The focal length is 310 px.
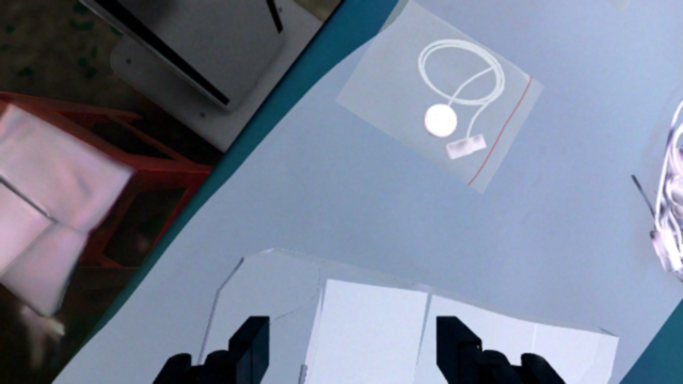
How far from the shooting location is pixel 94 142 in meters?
0.618

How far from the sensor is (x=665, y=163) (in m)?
0.256

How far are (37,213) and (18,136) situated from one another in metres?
0.151

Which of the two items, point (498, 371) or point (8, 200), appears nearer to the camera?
point (498, 371)

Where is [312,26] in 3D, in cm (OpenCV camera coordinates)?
(-6.9, -39.1, 72.4)

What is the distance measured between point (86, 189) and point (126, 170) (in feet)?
0.267

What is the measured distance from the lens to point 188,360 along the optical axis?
0.275ft

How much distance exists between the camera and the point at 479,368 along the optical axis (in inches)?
3.14

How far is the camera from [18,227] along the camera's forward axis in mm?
568

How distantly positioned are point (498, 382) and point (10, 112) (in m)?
0.850

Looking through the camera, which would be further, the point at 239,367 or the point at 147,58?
the point at 147,58

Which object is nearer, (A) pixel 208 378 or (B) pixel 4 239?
(A) pixel 208 378

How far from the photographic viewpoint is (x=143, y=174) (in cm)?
64.3

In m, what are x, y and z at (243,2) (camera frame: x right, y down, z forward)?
(-0.161, -0.312, 0.506)

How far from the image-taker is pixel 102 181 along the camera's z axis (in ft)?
1.880

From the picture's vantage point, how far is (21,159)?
573 mm

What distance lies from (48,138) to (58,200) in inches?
4.62
